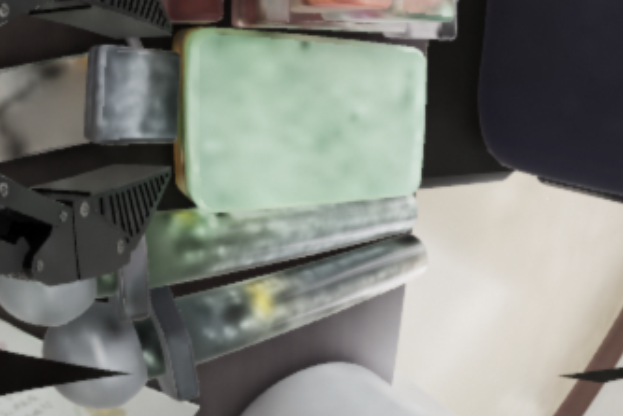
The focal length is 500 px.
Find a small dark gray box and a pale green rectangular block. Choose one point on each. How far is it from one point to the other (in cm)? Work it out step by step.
Small dark gray box: at (135, 94), depth ≈ 20.6 cm
Pale green rectangular block: at (249, 157), depth ≈ 22.9 cm
Gap in the image plane ≈ 5.5 cm
Depth gap = 22.9 − 20.6 = 2.3 cm
Total distance = √(gap in the image plane² + depth gap²) = √(5.5² + 2.3²) = 6.0 cm
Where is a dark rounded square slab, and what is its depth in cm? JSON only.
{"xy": [594, 45], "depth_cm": 52.5}
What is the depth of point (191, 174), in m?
0.220
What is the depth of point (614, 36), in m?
0.506
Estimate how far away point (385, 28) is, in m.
0.264
